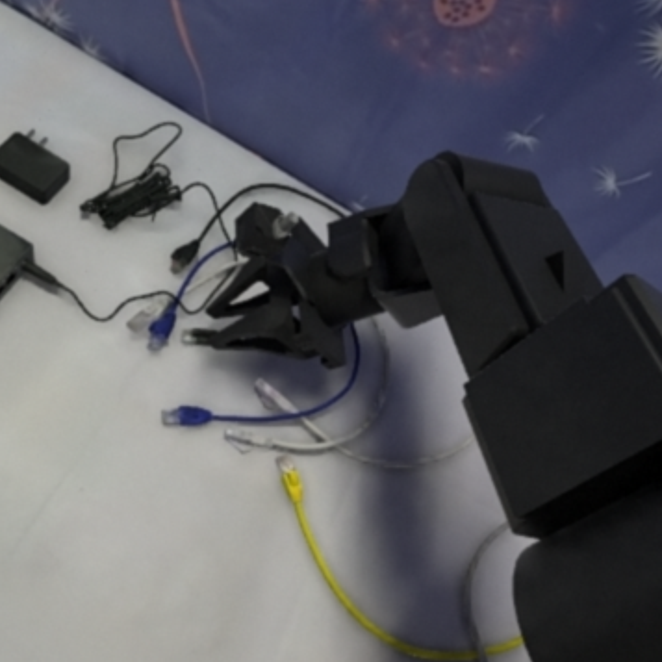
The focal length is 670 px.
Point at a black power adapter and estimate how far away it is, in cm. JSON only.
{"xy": [28, 171], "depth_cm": 55.6}
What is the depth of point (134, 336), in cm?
55.2
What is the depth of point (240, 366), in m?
0.571
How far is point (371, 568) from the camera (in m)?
0.539
